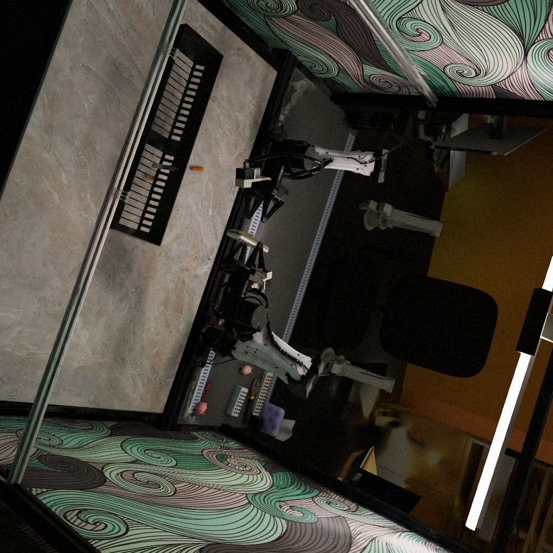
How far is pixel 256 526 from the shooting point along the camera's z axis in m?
1.345

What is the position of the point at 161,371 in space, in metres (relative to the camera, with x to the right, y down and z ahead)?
(-0.338, 0.278, 1.825)

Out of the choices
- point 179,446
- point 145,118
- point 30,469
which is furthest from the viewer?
point 179,446

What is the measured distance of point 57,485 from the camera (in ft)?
3.956

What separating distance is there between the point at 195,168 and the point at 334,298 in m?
1.454

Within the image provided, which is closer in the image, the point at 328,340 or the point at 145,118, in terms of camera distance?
the point at 145,118

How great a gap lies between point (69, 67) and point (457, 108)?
1.138 m

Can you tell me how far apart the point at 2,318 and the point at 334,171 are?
1.306m

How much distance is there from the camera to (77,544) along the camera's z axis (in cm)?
93.7

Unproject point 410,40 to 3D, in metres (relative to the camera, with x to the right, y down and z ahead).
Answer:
(0.357, -0.627, 1.653)

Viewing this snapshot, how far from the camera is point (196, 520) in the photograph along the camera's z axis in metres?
1.270

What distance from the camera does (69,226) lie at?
1.479 metres

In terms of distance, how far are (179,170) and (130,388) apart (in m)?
0.777

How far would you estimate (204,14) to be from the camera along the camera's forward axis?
165.5cm

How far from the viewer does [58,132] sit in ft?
4.603

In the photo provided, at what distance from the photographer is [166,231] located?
1721 millimetres

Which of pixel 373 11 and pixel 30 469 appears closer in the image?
pixel 30 469
